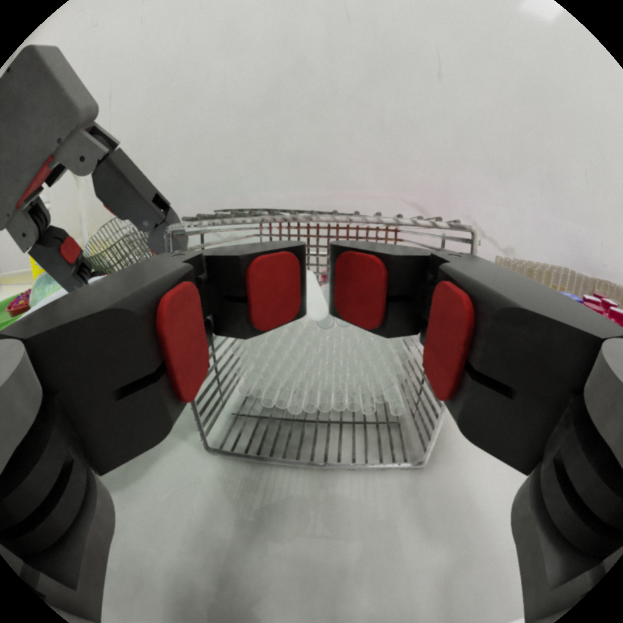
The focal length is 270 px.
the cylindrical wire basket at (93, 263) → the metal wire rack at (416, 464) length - 23.4 inches.
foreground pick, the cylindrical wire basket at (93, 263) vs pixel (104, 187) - Pixel (104, 187).
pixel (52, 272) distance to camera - 8.4 inches.
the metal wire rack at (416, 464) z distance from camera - 6.0 inches.
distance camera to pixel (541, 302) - 1.9 inches.
